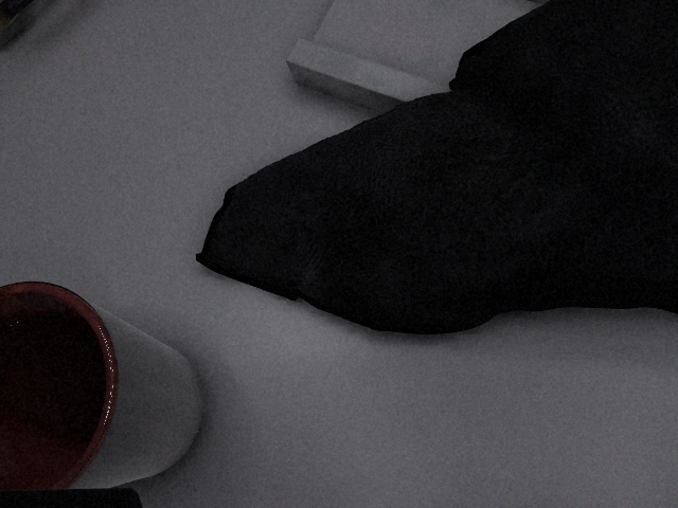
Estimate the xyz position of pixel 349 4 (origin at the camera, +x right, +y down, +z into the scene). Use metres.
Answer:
(0.006, -0.152, 0.374)

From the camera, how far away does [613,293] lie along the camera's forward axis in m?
0.272

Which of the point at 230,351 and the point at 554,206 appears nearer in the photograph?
the point at 554,206

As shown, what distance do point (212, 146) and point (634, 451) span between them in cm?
28.0

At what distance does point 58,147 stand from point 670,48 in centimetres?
34.7

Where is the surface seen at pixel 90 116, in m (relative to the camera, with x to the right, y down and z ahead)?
(-0.160, -0.088, 0.396)

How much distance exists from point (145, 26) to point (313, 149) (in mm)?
165

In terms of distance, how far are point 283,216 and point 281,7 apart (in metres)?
0.148

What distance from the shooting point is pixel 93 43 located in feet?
1.354

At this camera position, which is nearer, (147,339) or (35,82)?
(147,339)

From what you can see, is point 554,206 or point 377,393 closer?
point 554,206

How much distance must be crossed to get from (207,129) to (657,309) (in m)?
0.270

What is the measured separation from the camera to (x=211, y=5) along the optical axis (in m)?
0.404

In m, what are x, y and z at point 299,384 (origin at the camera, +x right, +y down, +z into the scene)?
(-0.021, 0.069, 0.323)

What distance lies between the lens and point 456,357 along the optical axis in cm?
31.3

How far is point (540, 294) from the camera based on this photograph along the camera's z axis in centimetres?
27.8

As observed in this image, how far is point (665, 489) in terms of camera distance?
28.1cm

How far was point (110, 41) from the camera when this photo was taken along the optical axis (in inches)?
16.17

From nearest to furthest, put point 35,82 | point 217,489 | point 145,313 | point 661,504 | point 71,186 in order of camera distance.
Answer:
1. point 661,504
2. point 217,489
3. point 145,313
4. point 71,186
5. point 35,82

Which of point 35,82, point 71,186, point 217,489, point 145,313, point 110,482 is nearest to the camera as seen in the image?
point 110,482

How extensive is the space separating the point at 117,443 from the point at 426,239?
162 mm

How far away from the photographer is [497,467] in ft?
0.970

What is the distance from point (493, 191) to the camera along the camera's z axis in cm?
29.4
